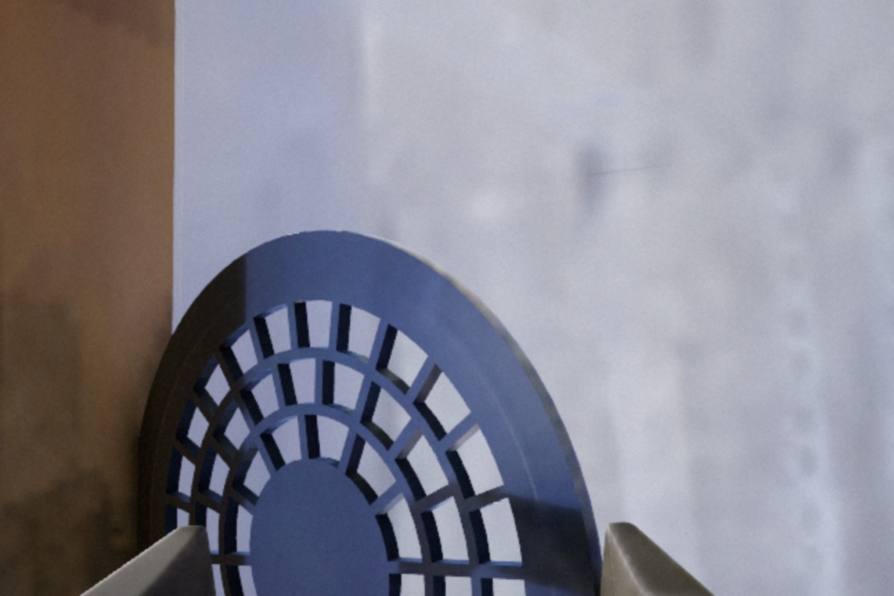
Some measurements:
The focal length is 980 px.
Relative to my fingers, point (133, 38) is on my left.
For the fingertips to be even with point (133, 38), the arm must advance 9.0 cm.
